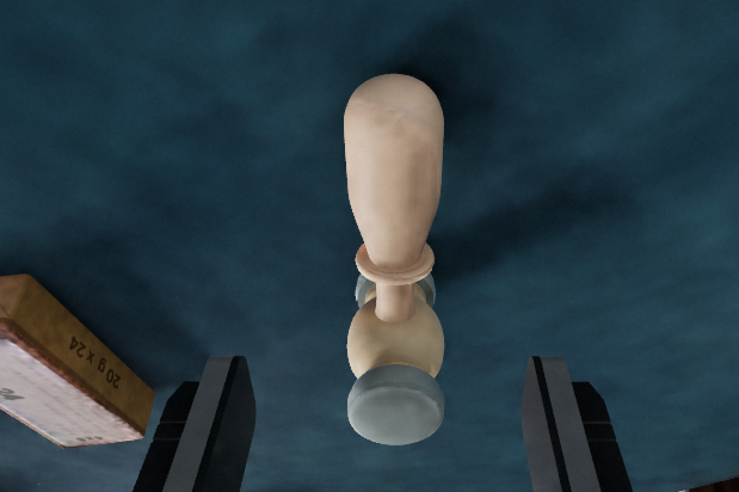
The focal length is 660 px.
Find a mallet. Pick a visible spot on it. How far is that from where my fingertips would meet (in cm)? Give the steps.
Where the fingertips would meet: at (387, 388), depth ≈ 14.5 cm
Mallet: at (401, 381), depth ≈ 21.5 cm
Forward = object depth − fingertip depth = 21.5 − 14.5 = 7.0 cm
Right of the fingertips ≈ 0.2 cm
Down from the fingertips ≈ 1.0 cm
Straight-line distance = √(forward² + right² + down²) = √(7.0² + 0.2² + 1.0²) = 7.1 cm
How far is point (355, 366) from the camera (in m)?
0.24
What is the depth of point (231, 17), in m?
0.19
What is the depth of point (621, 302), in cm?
29.7
